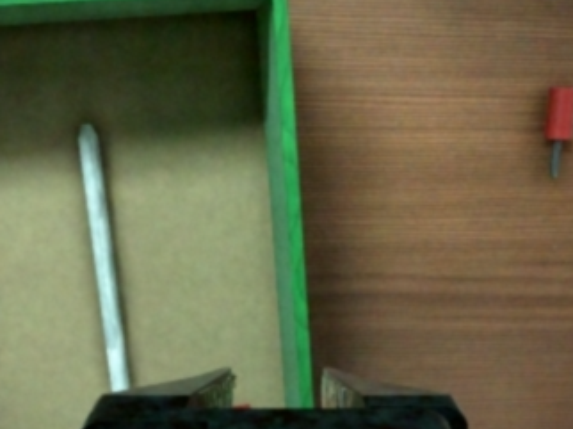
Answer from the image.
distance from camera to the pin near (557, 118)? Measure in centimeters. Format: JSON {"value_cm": 32.8}
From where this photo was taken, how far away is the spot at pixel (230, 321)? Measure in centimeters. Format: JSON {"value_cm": 33.7}
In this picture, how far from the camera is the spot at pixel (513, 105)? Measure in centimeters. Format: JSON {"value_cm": 33.6}
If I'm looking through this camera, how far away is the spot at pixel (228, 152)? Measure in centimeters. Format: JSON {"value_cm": 32.0}
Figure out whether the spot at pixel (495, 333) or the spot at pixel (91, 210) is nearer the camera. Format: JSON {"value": "spot at pixel (91, 210)"}
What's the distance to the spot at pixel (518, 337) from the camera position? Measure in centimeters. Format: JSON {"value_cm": 36.2}
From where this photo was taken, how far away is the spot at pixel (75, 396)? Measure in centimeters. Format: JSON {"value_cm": 33.6}
